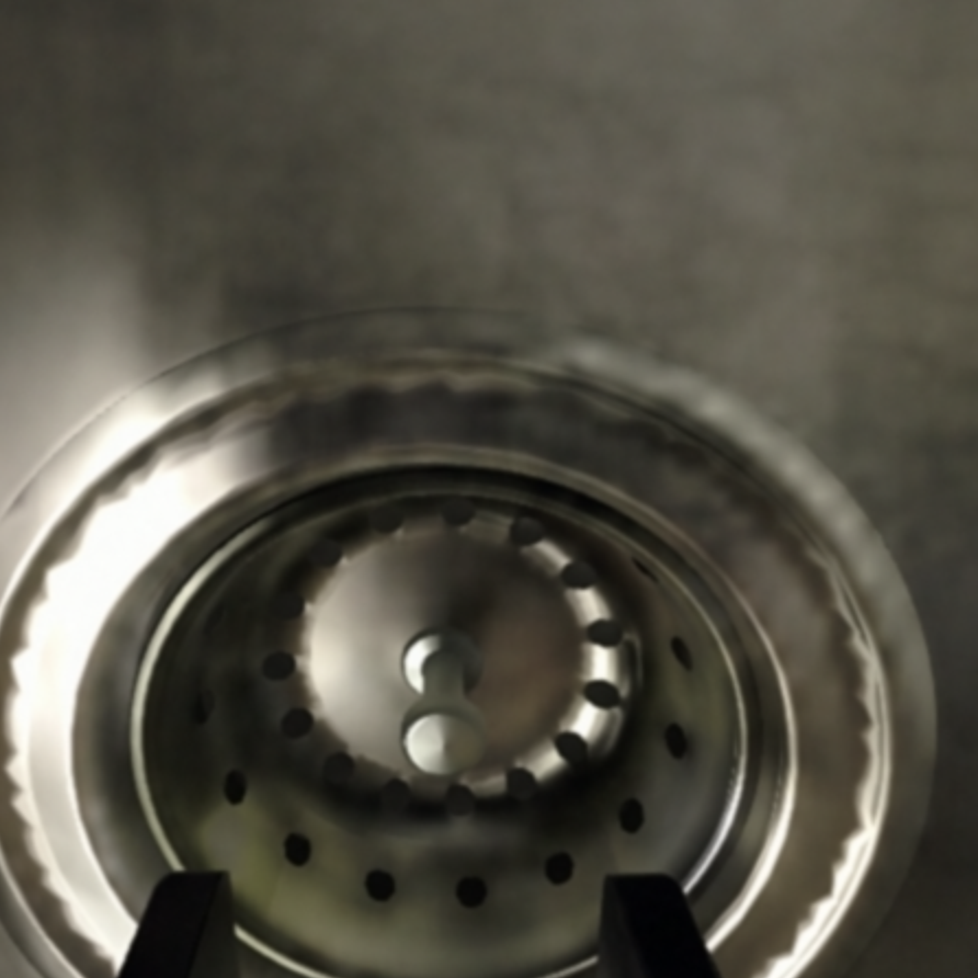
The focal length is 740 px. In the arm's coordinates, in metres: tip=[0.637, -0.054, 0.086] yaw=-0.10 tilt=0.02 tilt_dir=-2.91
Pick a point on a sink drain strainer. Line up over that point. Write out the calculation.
Sink drain strainer: at (459, 672)
Going straight down, the gripper lands at: (423, 761)
Error right in the picture ≈ 0.006 m
Error up in the picture ≈ 0.005 m
Picture right, in the arm's axes = (cos(yaw), sin(yaw)) = (cos(-0.10), sin(-0.10)) = (0.995, -0.100)
Picture up, in the arm's axes = (-sin(yaw), cos(yaw)) = (0.100, 0.995)
Move = error right * picture right + error up * picture up = 0.006 * (0.995, -0.100) + 0.005 * (0.100, 0.995) = (0.006, 0.004) m
Target = tip + move = (0.637, -0.054) + (0.006, 0.004) = (0.643, -0.050) m
Distance to move = sqrt(0.006^2 + 0.004^2) = 0.007 m
Already lined up (within 0.02 m)? 0.007 < 0.02, so yes
